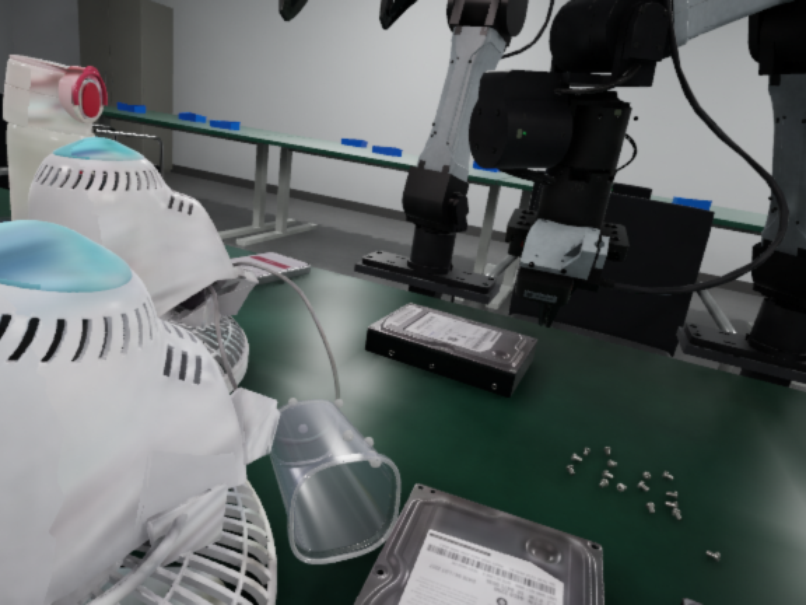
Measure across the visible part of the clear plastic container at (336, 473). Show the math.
True span ~ 9.1 cm
Endpoints: (320, 399), (355, 557)
Span in the image = sqrt((355 - 320)**2 + (557 - 399)**2) = 162 px
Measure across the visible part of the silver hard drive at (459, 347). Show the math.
True span ~ 14.7 cm
Endpoints: (379, 320), (525, 369)
Span in the image = sqrt((525 - 379)**2 + (369 - 320)**2) = 154 px
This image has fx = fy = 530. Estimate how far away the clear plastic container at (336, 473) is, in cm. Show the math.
Depth = focal length * true span / span in the image = 530 * 9.1 / 162 = 29.8 cm
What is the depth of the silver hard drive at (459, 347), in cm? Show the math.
Depth = focal length * true span / span in the image = 530 * 14.7 / 154 = 50.6 cm
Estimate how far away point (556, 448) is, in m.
0.396
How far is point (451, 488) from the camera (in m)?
0.335
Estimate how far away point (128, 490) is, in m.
0.181
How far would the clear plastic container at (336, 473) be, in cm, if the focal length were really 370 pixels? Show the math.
Depth = focal length * true span / span in the image = 370 * 9.1 / 162 = 20.8 cm
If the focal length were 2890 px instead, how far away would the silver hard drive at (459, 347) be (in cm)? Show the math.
Depth = focal length * true span / span in the image = 2890 * 14.7 / 154 = 275.9 cm
